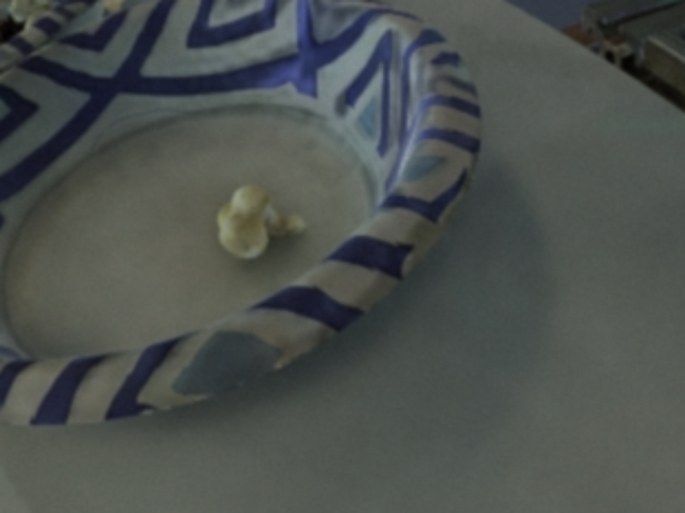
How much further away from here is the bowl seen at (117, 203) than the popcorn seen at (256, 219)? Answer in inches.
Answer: roughly 1.2 inches
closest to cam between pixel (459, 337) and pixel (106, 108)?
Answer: pixel (459, 337)
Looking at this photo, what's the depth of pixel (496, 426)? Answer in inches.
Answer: roughly 5.3 inches
